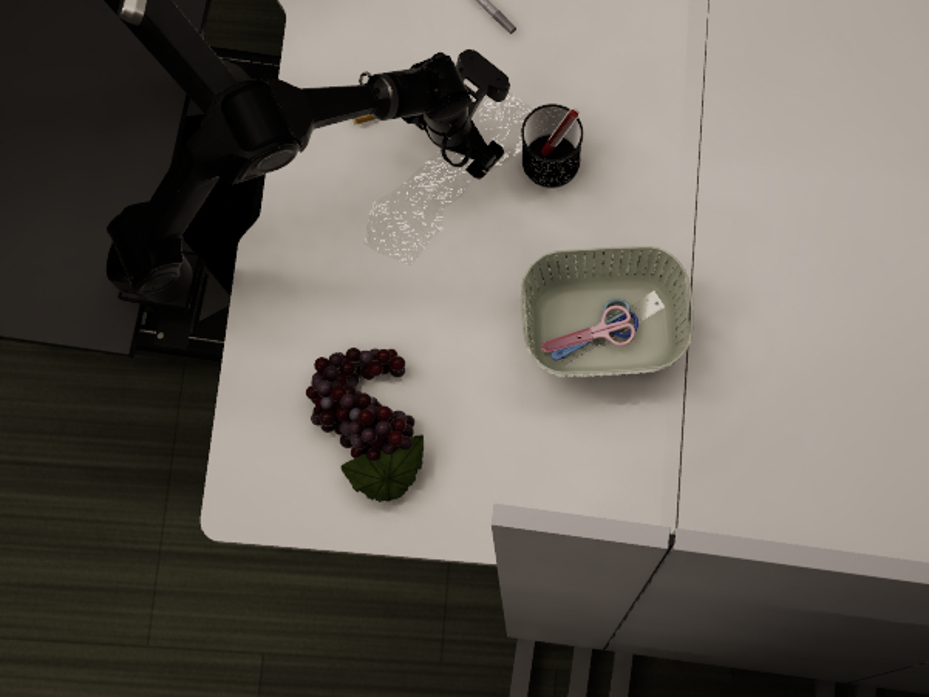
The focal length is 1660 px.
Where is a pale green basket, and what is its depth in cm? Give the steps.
Position in the image: (555, 316)
Edges: (521, 316), (692, 306)
Apparent size = √((692 - 521)² + (316 - 306)²) = 171 px
True size ≈ 22.5 cm
Distance = focal length × true size / apparent size = 1660 × 22.5 / 171 = 218.4 cm
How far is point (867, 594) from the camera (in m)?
1.640
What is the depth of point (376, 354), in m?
2.196
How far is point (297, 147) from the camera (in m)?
1.899
